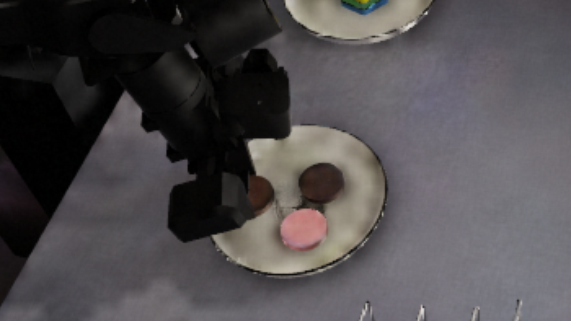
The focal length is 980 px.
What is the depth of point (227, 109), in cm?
78.2
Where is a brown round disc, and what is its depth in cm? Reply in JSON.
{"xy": [320, 178], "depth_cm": 95.3}
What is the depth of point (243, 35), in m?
0.735
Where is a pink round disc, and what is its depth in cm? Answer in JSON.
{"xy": [307, 235], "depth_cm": 91.6}
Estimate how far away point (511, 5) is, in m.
1.086
